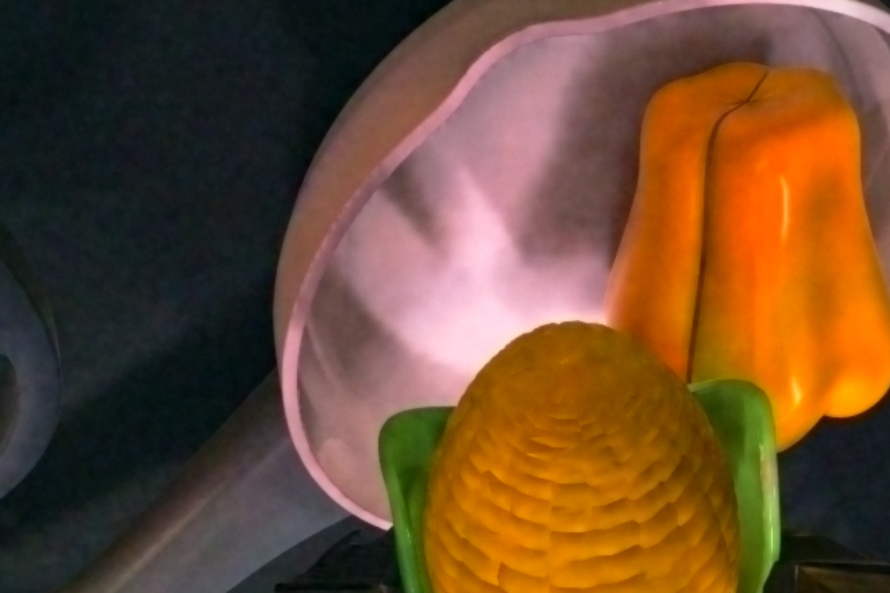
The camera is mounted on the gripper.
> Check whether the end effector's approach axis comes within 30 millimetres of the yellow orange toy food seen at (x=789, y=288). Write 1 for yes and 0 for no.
0
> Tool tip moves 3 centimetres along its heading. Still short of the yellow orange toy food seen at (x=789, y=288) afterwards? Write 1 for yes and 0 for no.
0
